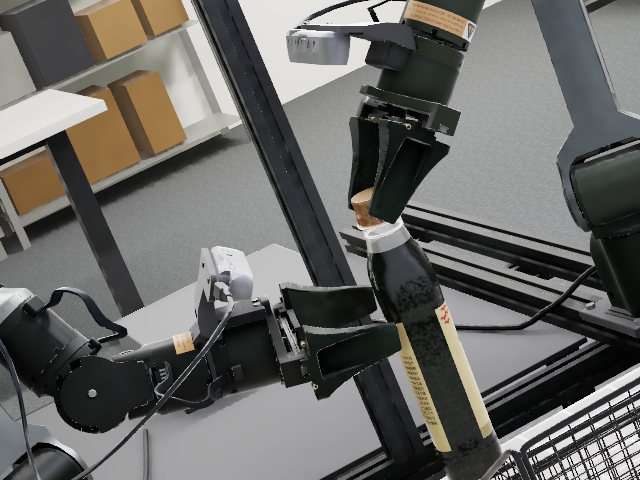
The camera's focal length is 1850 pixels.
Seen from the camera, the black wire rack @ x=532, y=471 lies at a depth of 0.96 m.
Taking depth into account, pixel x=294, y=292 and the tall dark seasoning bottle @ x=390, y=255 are 0.11 m apart.
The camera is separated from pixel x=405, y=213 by 2.40 m.
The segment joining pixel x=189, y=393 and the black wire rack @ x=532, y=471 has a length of 0.50 m.
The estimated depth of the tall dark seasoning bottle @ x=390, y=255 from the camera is 1.41 m.
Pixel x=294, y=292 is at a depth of 1.48 m.
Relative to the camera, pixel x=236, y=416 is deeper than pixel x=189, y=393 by 0.58 m.
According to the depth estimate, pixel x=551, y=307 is 1.84 m from the camera.
